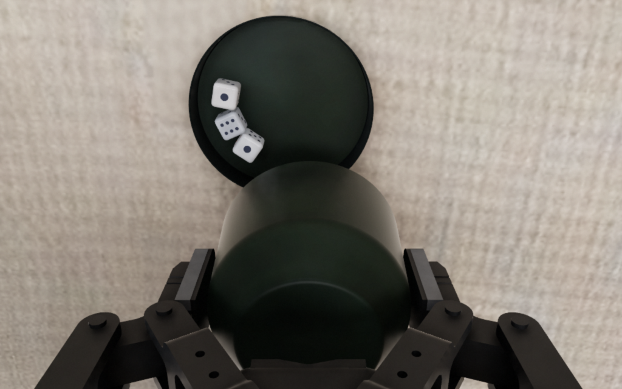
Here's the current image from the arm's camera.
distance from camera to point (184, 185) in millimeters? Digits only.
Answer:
273
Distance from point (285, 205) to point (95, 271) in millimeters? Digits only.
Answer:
163
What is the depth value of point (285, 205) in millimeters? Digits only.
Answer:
182
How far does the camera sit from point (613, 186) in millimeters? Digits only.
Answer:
270
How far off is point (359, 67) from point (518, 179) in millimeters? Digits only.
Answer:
100
